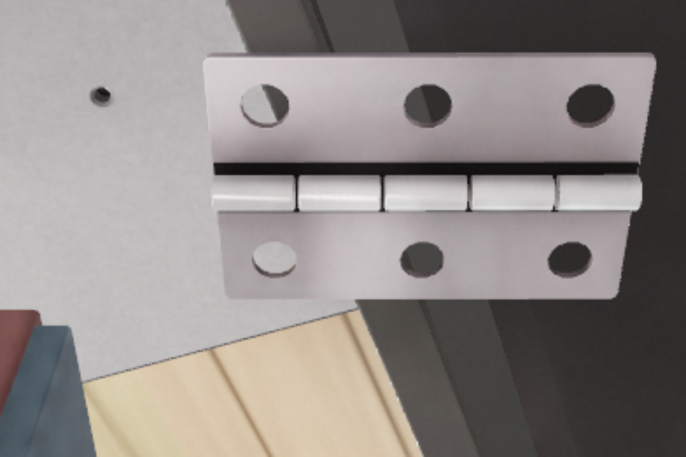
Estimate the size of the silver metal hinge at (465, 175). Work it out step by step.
True size ≈ 4.9 cm
Edges: (213, 175), (638, 175)
Size in the image = 638 - 213 = 425 px
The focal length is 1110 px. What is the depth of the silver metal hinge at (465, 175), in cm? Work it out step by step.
Distance = focal length × true size / size in the image = 1110 × 4.9 / 425 = 12.8 cm
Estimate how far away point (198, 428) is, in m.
1.304
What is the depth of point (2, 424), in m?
0.088
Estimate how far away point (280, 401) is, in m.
1.280
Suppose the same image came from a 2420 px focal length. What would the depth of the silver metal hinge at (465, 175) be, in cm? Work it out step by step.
Distance = focal length × true size / size in the image = 2420 × 4.9 / 425 = 27.9 cm
